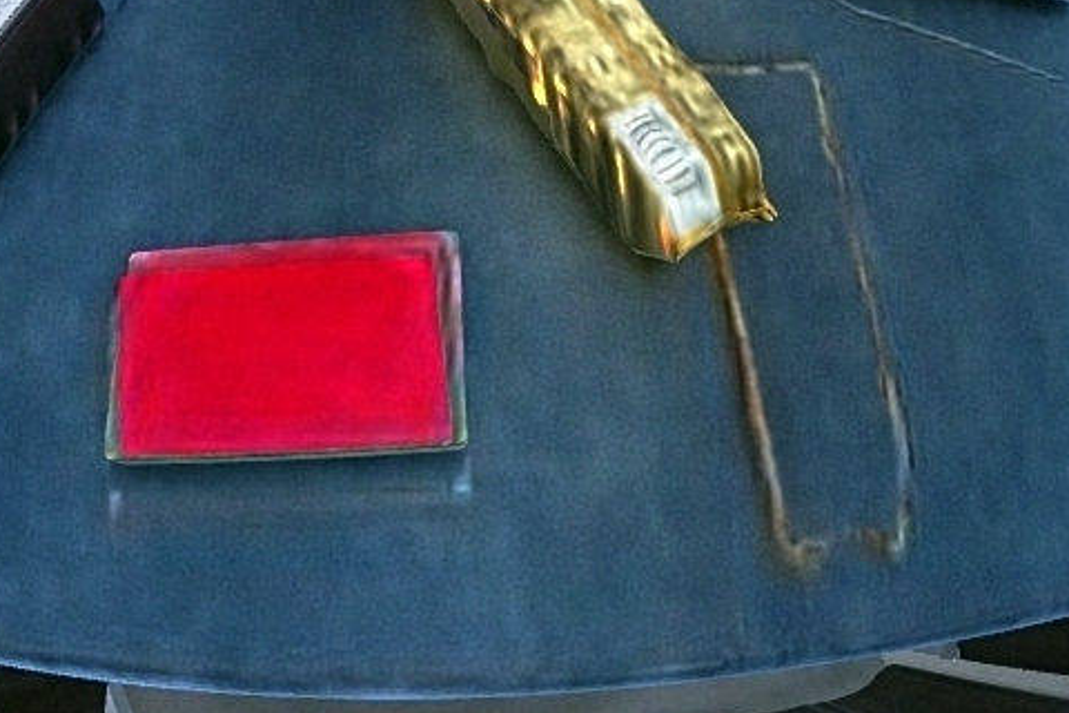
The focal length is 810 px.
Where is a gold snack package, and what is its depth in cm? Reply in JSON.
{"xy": [638, 165], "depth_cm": 25.7}
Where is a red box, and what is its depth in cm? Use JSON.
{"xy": [388, 355], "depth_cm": 25.9}
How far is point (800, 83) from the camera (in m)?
0.326
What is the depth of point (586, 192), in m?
0.300
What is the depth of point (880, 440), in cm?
28.3
